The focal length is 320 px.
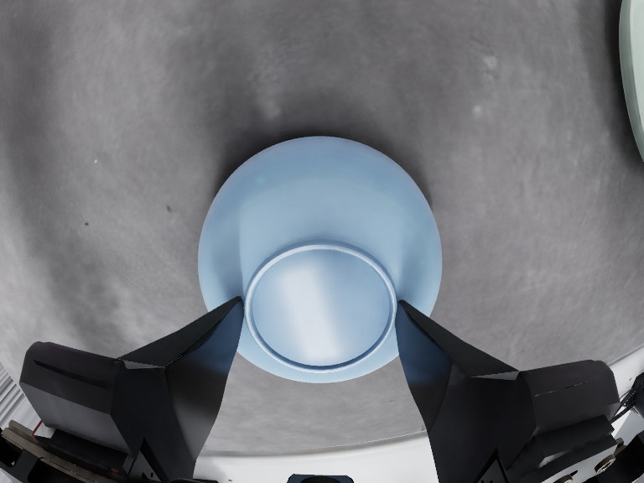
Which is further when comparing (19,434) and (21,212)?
(21,212)

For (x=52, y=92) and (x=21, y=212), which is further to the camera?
(x=21, y=212)

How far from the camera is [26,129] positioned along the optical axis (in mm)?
151

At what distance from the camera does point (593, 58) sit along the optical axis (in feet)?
0.43

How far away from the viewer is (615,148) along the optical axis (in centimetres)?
15.3

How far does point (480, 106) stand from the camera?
15.1 centimetres

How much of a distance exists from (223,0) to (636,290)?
40.9 centimetres

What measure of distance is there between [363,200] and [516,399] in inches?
3.41

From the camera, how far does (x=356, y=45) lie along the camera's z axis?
0.464 feet

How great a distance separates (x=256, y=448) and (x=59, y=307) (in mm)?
230

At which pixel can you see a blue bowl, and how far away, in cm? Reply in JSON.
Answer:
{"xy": [319, 201], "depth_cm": 11.6}

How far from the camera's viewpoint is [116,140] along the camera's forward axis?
15.9cm

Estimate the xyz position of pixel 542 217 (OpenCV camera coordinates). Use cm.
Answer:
(14.6, -1.6, 17.5)

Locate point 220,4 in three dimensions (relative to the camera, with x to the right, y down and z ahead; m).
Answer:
(-0.054, -0.127, 0.131)

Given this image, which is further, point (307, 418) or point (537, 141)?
point (307, 418)

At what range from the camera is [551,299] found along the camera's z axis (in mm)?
199

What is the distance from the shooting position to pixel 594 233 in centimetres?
17.8

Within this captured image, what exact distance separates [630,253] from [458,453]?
264 mm
